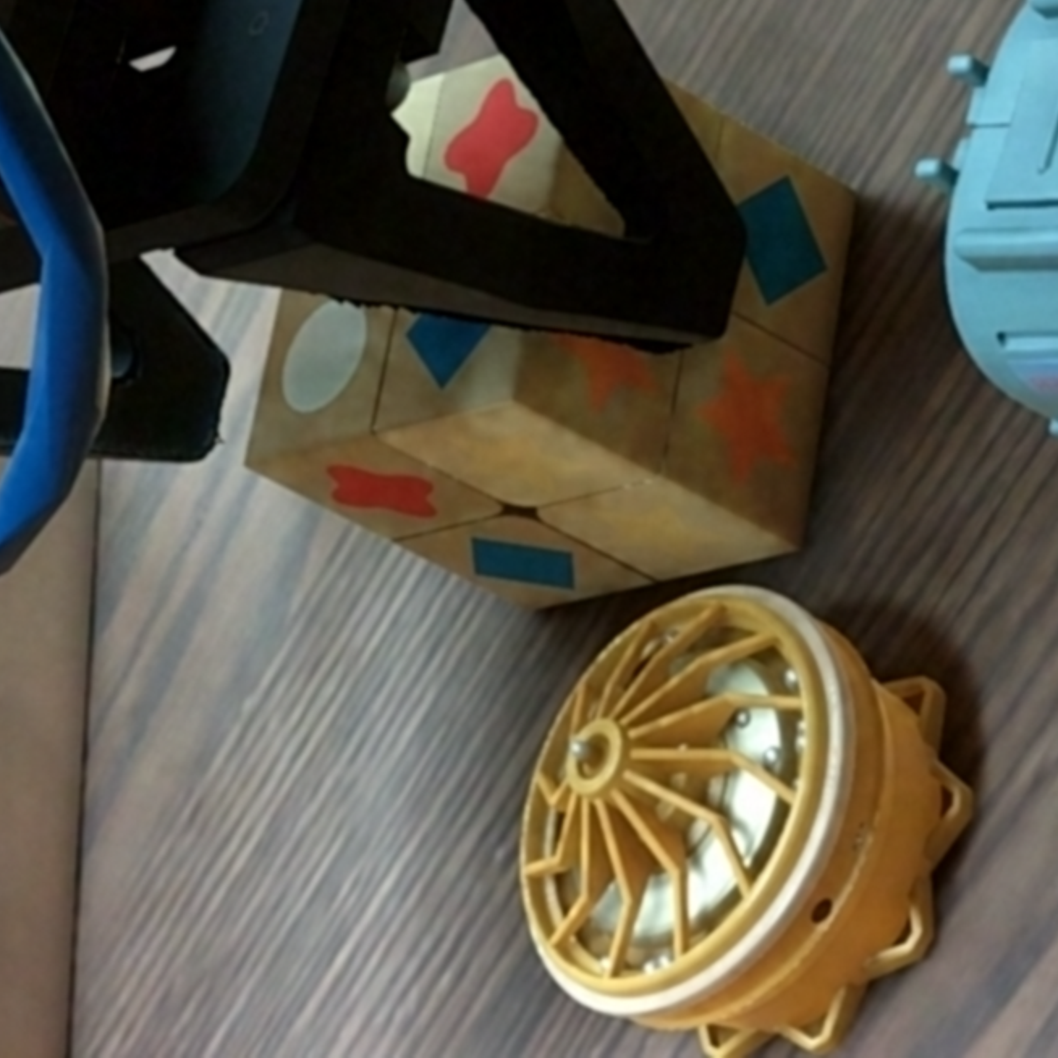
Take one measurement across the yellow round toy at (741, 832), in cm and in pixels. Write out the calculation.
Real span: about 5.0 cm
Edge pixels: (663, 1028), (825, 624)
Span in the image = sqrt((825 - 663)^2 + (1028 - 624)^2) = 435 px
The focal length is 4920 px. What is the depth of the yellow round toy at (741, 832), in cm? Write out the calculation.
Distance from the camera = focal length * real span / span in the image = 4920 * 5.0 / 435 = 56.6 cm
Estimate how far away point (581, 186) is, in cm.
58.1
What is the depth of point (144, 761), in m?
0.682
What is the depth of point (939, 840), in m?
0.556
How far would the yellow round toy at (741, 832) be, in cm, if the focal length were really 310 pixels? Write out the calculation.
Distance from the camera = focal length * real span / span in the image = 310 * 5.0 / 435 = 3.6 cm
